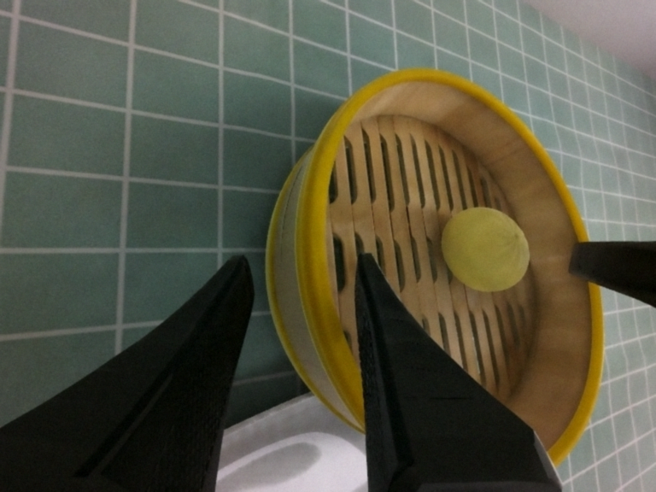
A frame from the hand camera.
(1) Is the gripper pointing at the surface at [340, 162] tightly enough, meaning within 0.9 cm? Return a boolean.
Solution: False
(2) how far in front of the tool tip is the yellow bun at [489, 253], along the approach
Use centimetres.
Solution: Roughly 3.9 cm.
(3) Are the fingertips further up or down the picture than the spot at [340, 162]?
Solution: Down.
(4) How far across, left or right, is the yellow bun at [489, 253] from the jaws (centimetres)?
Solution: 10.0 cm right.
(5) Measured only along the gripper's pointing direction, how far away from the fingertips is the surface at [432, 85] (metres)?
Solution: Roughly 0.115 m.
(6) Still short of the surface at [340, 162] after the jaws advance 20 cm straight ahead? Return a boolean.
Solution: False
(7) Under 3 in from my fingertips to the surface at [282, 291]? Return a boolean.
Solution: True
